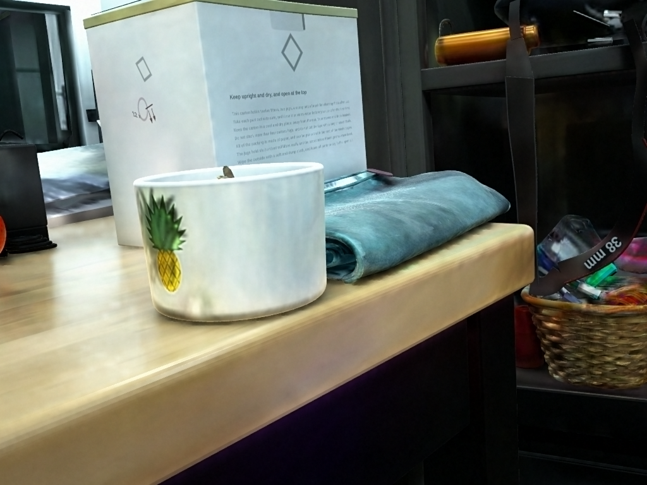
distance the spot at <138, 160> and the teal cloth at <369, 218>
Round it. 18 cm
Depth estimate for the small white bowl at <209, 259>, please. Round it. 24 cm
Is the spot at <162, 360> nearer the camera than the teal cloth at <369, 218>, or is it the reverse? the spot at <162, 360>
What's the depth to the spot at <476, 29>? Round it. 101 cm
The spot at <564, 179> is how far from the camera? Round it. 112 cm
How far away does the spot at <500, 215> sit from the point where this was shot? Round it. 115 cm
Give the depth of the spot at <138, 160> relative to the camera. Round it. 42 cm
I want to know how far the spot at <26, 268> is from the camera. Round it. 40 cm
